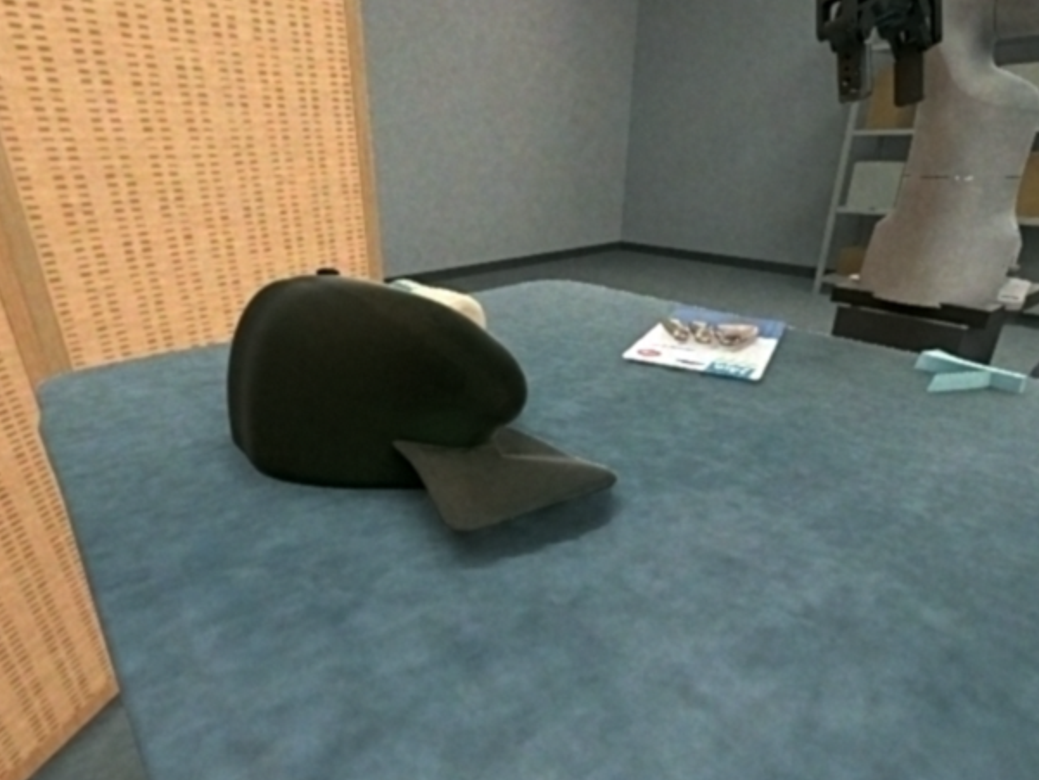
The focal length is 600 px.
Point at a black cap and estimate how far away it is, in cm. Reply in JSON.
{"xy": [393, 409], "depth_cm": 35.3}
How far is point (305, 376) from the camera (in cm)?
35.3
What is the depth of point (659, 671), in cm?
24.3
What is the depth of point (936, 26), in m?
0.50
